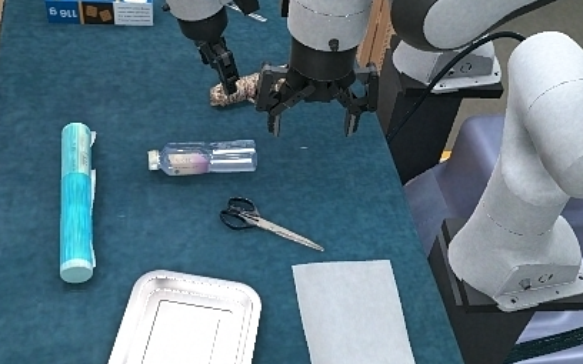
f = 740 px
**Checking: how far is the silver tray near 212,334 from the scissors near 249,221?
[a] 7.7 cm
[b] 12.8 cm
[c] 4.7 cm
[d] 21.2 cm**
d

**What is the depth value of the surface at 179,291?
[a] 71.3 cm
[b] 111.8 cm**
b

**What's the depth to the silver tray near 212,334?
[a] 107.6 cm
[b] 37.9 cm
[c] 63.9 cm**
a

